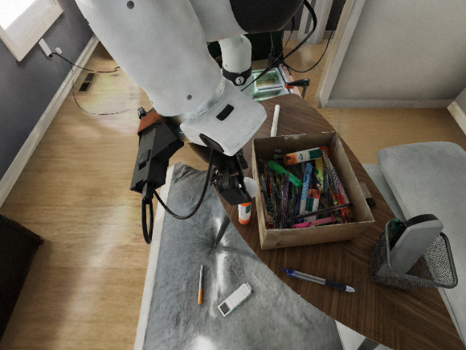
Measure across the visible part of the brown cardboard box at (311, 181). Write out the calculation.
Real size ≈ 25.0 cm
Edges: (306, 133), (318, 242)
Size in pixels = √((318 - 306)² + (242 - 133)²) = 110 px
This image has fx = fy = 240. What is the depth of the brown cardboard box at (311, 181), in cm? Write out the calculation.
Distance from the camera = focal length · real size / size in pixels = 240 · 25.0 / 110 = 54.5 cm
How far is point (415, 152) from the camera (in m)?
0.913
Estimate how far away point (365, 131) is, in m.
2.021
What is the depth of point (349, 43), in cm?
171.6
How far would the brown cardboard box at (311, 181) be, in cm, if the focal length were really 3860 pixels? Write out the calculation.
Distance from the camera = focal length · real size / size in pixels = 3860 · 25.0 / 110 = 877.3 cm
